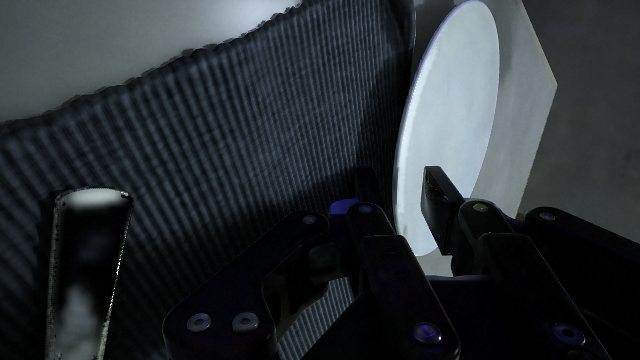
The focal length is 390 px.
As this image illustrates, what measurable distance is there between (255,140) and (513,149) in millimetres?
358

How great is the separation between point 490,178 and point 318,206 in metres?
0.258

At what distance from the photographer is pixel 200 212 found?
108 mm

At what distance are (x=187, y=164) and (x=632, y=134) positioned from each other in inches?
53.84

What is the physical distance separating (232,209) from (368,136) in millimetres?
76

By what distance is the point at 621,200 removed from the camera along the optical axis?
110.4cm

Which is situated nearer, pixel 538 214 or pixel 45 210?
pixel 45 210

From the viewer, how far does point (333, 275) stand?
4.87 inches

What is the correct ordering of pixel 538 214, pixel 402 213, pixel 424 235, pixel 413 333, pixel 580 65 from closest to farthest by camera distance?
pixel 413 333
pixel 538 214
pixel 402 213
pixel 424 235
pixel 580 65

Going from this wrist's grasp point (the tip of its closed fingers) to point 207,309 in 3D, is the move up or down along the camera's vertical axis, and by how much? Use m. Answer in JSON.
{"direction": "down", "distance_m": 0.025}

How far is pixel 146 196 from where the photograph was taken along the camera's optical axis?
3.74 inches

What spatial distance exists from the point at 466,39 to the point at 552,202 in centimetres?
120.1

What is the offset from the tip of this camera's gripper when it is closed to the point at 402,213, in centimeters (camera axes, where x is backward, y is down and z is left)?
(-1.7, 1.3, -0.7)

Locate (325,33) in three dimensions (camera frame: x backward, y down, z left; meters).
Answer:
(-0.129, -0.049, -0.002)

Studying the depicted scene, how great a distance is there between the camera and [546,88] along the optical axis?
1.451 feet

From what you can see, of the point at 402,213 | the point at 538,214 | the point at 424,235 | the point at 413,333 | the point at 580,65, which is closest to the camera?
the point at 413,333

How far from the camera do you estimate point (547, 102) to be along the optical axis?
0.469 meters

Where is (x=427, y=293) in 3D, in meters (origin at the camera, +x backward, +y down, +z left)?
(-0.081, 0.024, -0.023)

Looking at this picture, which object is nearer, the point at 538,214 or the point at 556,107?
the point at 538,214

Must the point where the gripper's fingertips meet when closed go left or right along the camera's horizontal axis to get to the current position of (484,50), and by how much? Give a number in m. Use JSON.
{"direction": "right", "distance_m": 0.063}

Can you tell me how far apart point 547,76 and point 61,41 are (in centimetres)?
47.4

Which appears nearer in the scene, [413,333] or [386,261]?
[413,333]

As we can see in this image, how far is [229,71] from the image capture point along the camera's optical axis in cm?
10.2

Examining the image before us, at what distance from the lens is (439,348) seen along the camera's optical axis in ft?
0.224

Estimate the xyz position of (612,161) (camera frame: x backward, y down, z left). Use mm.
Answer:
(-1123, -54, -850)

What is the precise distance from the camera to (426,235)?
22.5 cm

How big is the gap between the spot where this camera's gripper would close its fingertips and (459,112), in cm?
8.3
